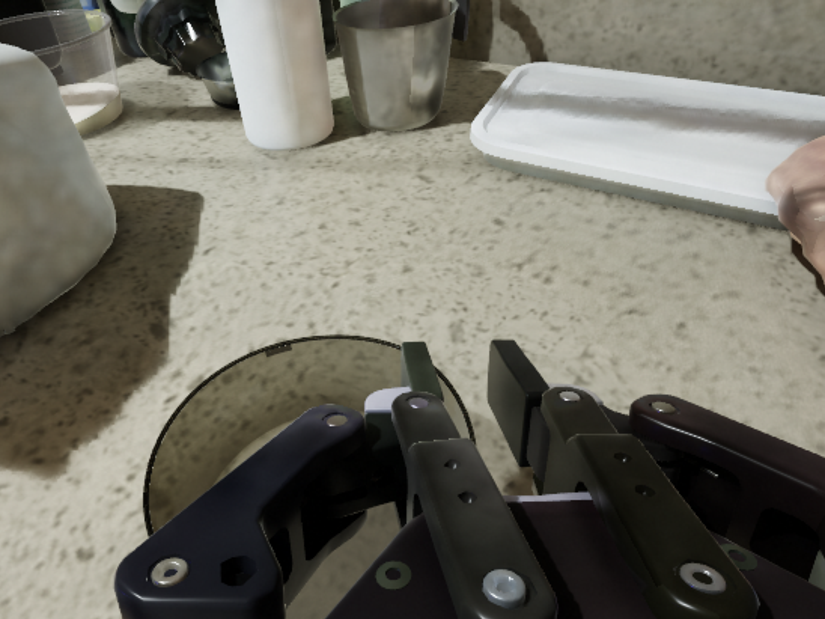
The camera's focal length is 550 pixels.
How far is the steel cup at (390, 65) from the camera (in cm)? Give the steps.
Physical size ≈ 8.1 cm
Endpoints: (343, 65), (448, 65)
Apparent size = 448 - 343 = 105 px
Depth = focal length × physical size / apparent size = 550 × 8.1 / 105 = 42.4 cm
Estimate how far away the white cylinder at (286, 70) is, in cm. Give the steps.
Physical size ≈ 6.9 cm
Endpoints: (233, 77), (326, 66)
Apparent size = √((326 - 233)² + (77 - 66)²) = 94 px
Depth = focal length × physical size / apparent size = 550 × 6.9 / 94 = 40.4 cm
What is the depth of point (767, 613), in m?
0.07
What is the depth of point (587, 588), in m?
0.08
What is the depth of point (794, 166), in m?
0.29
